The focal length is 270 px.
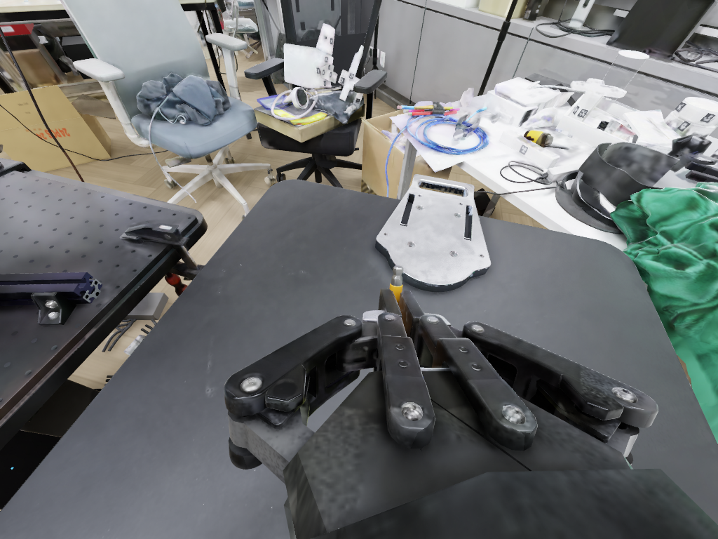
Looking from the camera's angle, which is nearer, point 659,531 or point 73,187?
point 659,531

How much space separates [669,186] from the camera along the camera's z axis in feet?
2.181

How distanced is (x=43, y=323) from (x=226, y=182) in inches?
53.82

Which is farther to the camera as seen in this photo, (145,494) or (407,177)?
(407,177)

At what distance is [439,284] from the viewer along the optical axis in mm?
403

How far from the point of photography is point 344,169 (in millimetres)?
1983

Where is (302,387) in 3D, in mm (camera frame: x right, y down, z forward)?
(-16, 34, 78)

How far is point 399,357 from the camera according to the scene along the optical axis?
87mm

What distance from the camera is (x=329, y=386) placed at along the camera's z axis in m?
0.106

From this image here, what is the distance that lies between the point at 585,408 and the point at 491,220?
0.508 meters

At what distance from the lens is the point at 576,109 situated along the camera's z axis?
2.602ft

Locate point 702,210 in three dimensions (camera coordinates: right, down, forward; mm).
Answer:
(562, -96, 443)

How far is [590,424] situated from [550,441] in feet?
0.075

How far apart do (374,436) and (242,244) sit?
458mm

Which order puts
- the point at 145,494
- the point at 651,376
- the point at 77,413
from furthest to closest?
the point at 77,413, the point at 651,376, the point at 145,494

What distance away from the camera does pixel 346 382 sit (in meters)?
0.114

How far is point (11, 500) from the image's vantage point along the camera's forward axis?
0.840 feet
